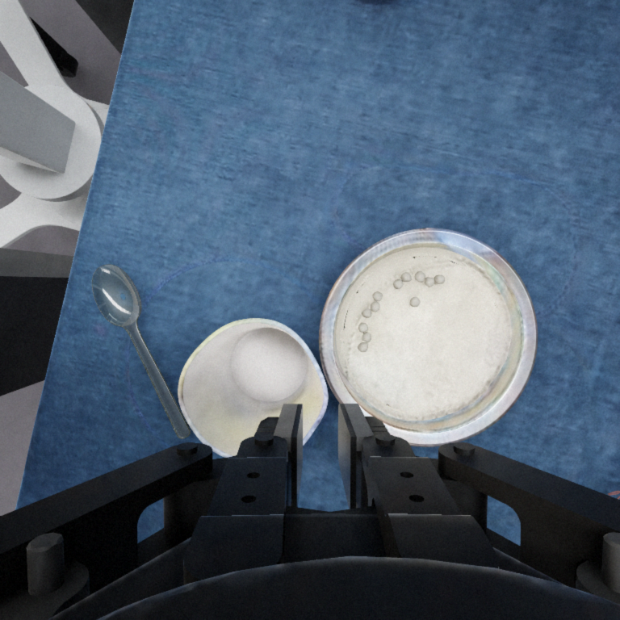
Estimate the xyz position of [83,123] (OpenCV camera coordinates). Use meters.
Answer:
(-0.340, -0.280, 0.655)

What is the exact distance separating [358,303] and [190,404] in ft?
0.40

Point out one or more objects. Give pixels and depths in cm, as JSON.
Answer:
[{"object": "metal bowl", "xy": [517, 312], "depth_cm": 27.4}, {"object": "metal spoon", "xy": [108, 279], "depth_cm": 30.6}]

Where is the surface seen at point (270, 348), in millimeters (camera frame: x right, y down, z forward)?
(-27, 27, 306)

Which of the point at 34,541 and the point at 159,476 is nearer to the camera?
the point at 34,541

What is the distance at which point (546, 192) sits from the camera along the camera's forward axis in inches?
11.95

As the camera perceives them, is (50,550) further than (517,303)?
No

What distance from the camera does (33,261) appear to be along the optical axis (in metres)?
0.58

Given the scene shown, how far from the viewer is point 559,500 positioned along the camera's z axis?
8.2 cm

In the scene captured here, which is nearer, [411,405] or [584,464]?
[411,405]

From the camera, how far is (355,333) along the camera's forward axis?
289 mm

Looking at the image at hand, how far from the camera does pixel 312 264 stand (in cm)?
30.7

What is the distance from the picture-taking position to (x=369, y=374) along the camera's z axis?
29.2 cm

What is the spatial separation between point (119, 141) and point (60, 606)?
0.30 metres

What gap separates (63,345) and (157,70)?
20.3cm

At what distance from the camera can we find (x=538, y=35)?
0.30m

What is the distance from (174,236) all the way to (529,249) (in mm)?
249

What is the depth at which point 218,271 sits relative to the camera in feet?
1.01
